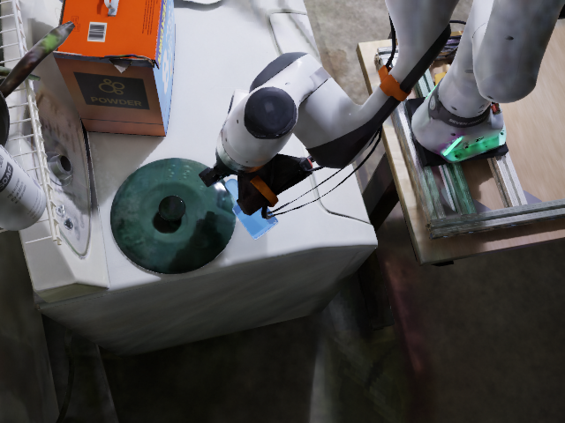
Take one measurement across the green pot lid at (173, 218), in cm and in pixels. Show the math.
Real span ≈ 24.3 cm
Edges: (173, 157), (173, 274)
Span in pixels = 274 − 157 = 117 px
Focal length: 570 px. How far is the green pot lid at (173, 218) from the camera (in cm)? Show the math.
Depth = focal length × real span ÷ span in pixels = 570 × 24.3 ÷ 117 = 118.4 cm
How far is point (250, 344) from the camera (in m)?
1.985
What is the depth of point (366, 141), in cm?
80.0
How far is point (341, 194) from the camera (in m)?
1.231
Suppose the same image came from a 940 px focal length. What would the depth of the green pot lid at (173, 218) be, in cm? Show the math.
Depth = focal length × real span ÷ span in pixels = 940 × 24.3 ÷ 117 = 195.2 cm
